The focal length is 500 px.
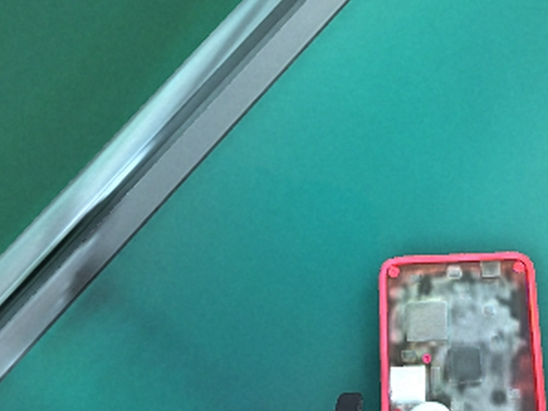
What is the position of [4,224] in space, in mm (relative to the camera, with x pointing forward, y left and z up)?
(283, 118, -9)

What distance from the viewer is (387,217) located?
0.704ft

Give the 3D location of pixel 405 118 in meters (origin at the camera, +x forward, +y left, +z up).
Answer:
(0.220, -0.062, 0.040)

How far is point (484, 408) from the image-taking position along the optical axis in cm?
17.8

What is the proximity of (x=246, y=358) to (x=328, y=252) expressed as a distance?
0.056m

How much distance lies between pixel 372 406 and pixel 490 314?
0.202 ft

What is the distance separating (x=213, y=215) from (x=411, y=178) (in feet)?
0.297

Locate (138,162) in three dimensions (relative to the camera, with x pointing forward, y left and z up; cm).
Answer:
(26.1, 5.6, 2.0)

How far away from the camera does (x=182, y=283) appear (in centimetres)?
24.0

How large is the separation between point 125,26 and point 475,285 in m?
0.217

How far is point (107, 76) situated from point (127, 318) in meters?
0.121

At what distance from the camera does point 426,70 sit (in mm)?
221

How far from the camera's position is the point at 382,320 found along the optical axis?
194mm

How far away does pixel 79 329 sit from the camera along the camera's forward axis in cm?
25.1

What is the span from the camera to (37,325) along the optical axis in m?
0.255

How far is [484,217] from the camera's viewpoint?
0.200 meters

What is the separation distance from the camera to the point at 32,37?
301 millimetres
